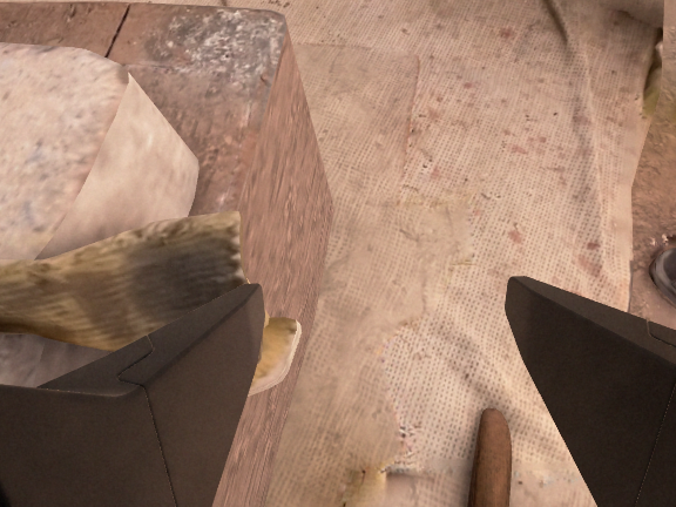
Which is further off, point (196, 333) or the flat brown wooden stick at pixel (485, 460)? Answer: the flat brown wooden stick at pixel (485, 460)
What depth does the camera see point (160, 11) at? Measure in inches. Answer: 11.4 in
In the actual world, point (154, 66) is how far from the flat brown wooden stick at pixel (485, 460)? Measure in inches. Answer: 16.5 in
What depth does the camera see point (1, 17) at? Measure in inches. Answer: 12.2 in
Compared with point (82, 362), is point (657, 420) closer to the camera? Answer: yep
